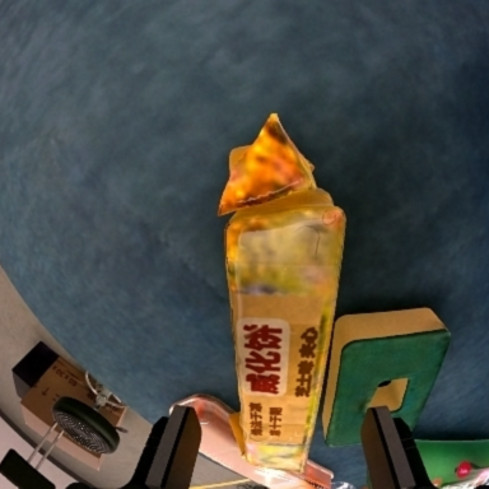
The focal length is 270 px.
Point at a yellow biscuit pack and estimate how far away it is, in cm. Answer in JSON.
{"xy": [298, 217], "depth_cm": 8.1}
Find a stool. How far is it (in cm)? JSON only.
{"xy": [105, 442], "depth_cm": 68.2}
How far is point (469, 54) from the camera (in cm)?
11.0
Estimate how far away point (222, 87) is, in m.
0.12
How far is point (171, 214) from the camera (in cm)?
14.1
